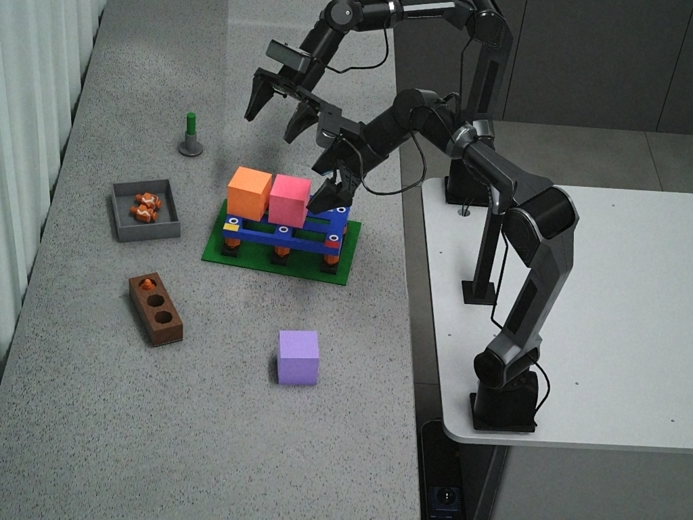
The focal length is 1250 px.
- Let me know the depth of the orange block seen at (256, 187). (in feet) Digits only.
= 6.9
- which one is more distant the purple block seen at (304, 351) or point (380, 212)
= point (380, 212)
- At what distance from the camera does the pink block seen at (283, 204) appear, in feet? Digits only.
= 6.9
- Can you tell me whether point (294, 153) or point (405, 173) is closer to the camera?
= point (294, 153)
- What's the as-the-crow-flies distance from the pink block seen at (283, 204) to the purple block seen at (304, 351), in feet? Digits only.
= 1.0
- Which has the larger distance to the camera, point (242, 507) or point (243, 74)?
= point (243, 74)
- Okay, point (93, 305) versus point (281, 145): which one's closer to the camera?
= point (93, 305)
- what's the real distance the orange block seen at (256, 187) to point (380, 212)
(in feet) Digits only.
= 0.9
